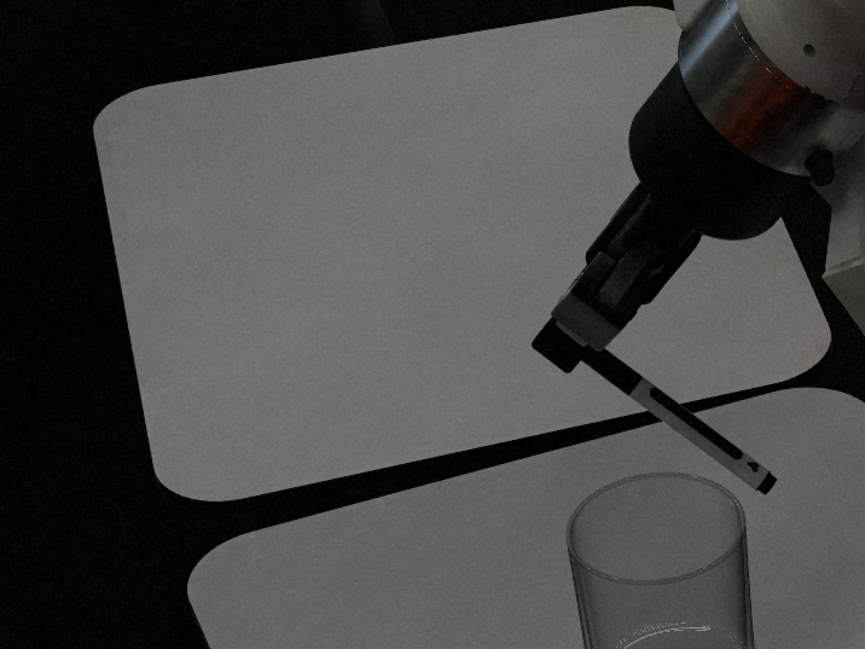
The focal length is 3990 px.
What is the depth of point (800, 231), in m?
3.28
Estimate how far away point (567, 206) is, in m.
2.19
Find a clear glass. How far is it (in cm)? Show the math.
Position in the image: (663, 592)
Opposite edges: (578, 611), (750, 586)
Apparent span = sqrt((750 - 578)**2 + (611 - 586)**2) = 174 px
Actual span ~ 7.9 cm
Distance from the camera = focal length * actual span / apparent span = 3990 * 7.9 / 174 = 181.2 cm
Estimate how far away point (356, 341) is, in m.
2.10
